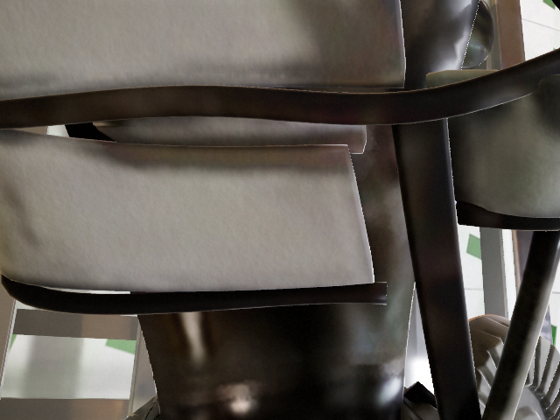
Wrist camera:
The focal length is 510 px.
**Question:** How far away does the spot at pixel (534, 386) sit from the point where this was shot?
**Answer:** Close to 24.7 cm.

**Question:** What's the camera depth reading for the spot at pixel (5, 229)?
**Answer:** About 6.6 cm.

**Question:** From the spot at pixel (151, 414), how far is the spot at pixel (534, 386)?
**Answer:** My estimate is 22.4 cm.

